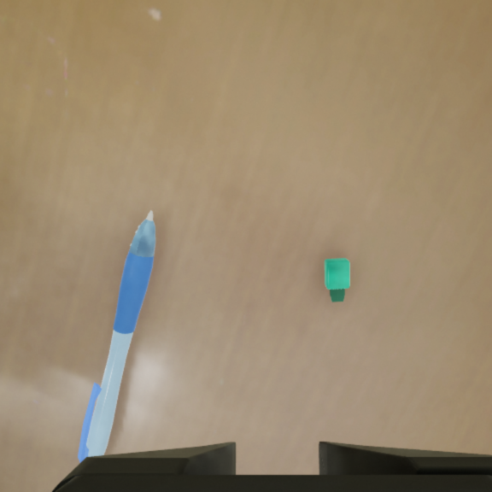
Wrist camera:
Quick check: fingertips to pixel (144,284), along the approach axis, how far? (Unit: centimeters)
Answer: 1.7 cm.
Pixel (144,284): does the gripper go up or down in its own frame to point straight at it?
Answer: Up.
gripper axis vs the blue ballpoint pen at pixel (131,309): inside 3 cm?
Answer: No.
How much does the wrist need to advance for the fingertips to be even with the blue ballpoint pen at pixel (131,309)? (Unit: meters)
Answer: 0.019 m.
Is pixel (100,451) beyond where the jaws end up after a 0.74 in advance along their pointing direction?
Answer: Yes.
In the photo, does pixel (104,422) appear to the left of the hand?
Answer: Yes.
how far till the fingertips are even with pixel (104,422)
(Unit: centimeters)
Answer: 3.9 cm.
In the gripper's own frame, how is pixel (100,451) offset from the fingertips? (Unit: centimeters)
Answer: 8.4 cm to the left, then 1.7 cm down, then 4.5 cm forward.
